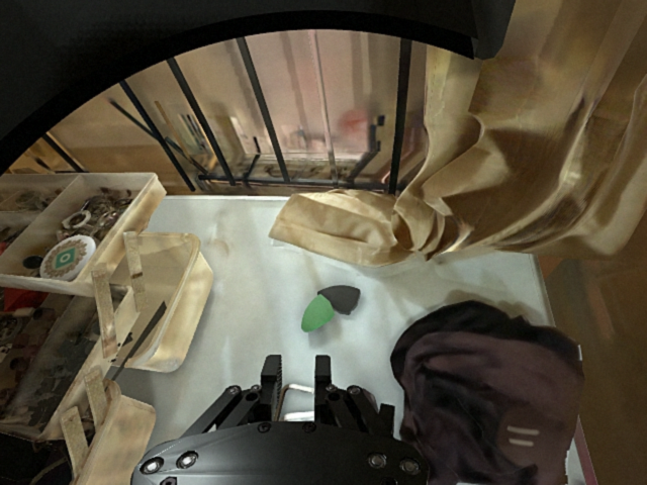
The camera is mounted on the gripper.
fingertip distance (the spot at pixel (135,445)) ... 32 cm
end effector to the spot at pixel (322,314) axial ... 24 cm
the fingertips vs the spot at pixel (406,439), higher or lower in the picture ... higher
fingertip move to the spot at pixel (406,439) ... right 11 cm, down 18 cm and forward 15 cm
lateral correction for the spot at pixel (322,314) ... right
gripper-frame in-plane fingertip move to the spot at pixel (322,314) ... right 1 cm and down 7 cm
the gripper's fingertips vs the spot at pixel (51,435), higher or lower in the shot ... higher
